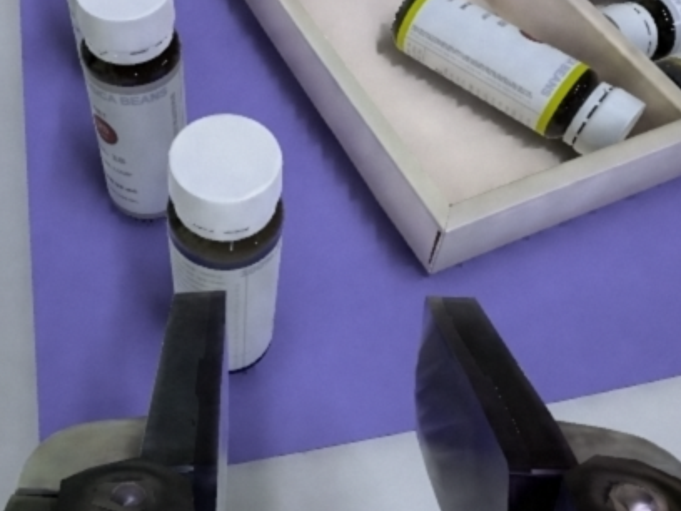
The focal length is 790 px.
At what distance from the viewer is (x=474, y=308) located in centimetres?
10.6

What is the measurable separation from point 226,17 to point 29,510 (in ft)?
0.76

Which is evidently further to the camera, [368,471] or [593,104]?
[593,104]

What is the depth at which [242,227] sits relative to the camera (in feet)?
0.48

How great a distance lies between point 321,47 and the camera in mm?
232

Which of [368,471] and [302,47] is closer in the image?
[368,471]

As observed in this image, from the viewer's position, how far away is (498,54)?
24.3 cm

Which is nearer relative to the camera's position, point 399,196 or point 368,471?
point 368,471

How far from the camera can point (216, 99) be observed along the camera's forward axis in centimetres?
25.3

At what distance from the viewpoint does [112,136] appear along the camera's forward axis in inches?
7.52

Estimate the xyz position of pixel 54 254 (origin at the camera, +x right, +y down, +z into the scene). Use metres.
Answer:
(-0.081, 0.000, 0.216)

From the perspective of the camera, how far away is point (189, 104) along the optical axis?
251mm

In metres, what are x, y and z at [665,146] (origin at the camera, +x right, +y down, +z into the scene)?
(0.087, -0.030, 0.225)

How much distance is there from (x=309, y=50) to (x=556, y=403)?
0.12 m

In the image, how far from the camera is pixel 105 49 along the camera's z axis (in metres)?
0.17

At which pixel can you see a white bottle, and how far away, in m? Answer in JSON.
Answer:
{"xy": [526, 80], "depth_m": 0.241}

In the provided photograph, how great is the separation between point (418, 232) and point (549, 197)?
0.116 ft

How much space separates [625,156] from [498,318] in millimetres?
55
